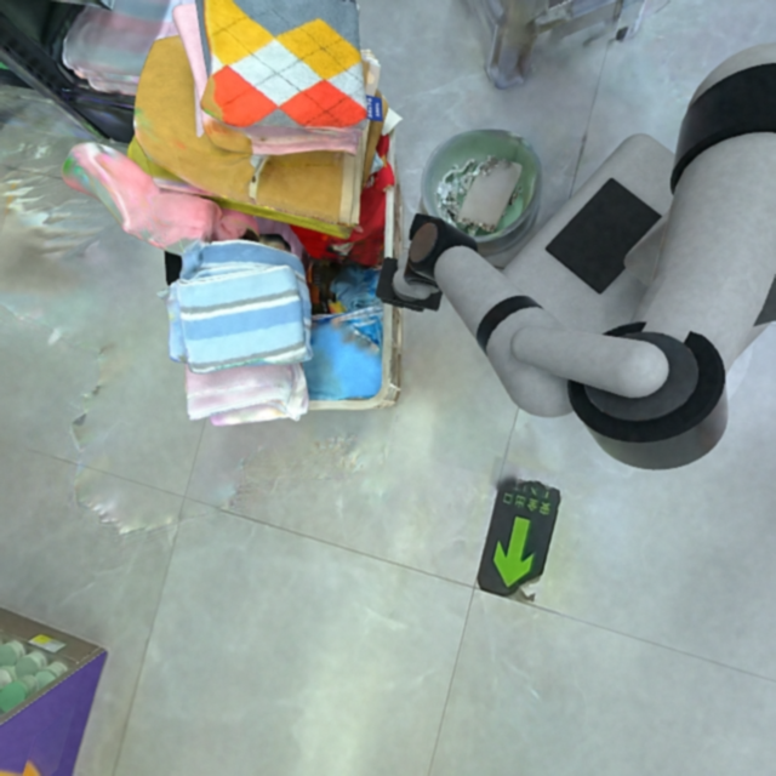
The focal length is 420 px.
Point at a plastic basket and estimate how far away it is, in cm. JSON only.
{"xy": [388, 374], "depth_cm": 78.9}
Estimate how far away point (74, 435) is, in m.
1.202
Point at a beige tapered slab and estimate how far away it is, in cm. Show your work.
Pixel: (505, 175)
Endpoints: (471, 185), (507, 202)
Size in the image = √((507 − 471)² + (202 − 185)²) = 40 px
Physical size ≈ 10.2 cm
Depth = focal length × physical size / size in the image = 420 × 10.2 / 40 = 107.1 cm
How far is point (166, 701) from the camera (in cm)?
112.2
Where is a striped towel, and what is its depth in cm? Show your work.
Pixel: (284, 338)
Endpoints: (183, 329), (303, 311)
Size in the image = √((303 − 183)² + (329 − 311)²) = 121 px
Physical size ≈ 18.3 cm
Depth = focal length × physical size / size in the image = 420 × 18.3 / 121 = 63.5 cm
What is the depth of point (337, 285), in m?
1.051
